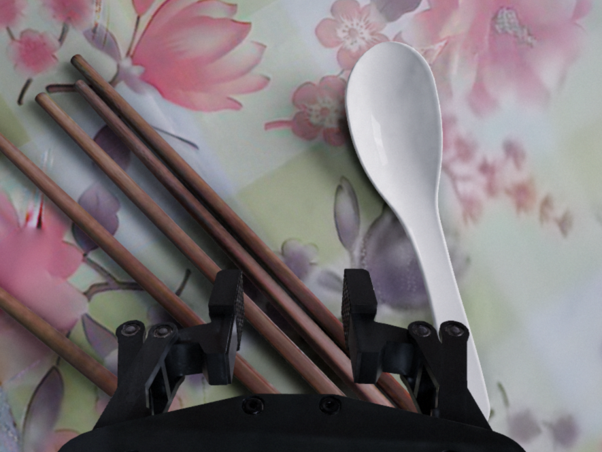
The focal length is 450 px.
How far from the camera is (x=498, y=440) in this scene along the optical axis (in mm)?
87

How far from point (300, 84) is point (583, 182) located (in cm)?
13.5

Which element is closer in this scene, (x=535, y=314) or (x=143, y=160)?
(x=143, y=160)

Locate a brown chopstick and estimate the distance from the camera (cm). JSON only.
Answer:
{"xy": [210, 197], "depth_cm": 18.0}

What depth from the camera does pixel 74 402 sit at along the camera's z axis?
17.7 centimetres

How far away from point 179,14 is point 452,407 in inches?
6.94

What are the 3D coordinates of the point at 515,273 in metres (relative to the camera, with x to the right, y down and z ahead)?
(0.095, 0.021, 0.202)

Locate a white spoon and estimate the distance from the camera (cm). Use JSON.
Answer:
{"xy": [409, 138], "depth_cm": 19.1}

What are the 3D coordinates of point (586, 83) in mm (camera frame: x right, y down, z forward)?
(130, -65, 210)

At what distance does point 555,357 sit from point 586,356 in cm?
1.5

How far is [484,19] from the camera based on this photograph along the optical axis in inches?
8.07

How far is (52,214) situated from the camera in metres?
0.18

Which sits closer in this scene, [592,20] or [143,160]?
[143,160]

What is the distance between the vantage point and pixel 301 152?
19.2 centimetres

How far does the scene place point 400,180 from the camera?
7.51 inches

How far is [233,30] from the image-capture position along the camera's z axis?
0.19 metres

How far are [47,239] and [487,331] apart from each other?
0.621 feet

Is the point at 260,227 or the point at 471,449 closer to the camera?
the point at 471,449

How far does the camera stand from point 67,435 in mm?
176
